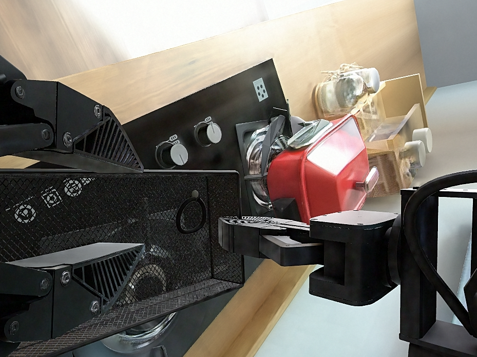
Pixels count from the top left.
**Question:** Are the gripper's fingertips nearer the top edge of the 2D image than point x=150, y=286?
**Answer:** yes

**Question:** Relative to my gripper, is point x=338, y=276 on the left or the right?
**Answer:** right

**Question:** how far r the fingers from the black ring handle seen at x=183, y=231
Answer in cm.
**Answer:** about 14.5 centimetres

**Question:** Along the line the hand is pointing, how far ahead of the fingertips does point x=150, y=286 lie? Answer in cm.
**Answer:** about 12.1 centimetres

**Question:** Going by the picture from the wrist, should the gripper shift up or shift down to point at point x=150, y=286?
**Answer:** down

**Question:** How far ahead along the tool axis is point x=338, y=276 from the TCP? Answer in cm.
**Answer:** about 5.7 centimetres

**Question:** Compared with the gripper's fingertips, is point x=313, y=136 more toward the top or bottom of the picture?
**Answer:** top

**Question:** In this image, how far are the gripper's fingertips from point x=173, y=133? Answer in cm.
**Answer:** about 44.0 centimetres

